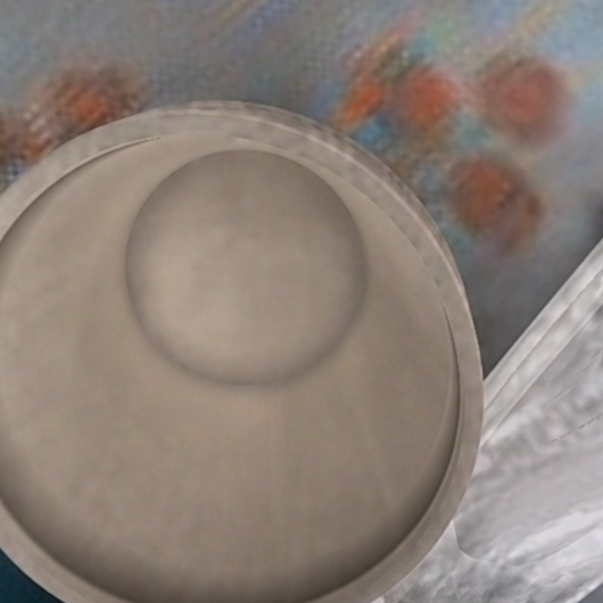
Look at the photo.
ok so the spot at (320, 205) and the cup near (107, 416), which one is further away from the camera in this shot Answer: the spot at (320, 205)
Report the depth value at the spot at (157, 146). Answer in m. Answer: about 0.122 meters
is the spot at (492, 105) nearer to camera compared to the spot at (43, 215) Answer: no
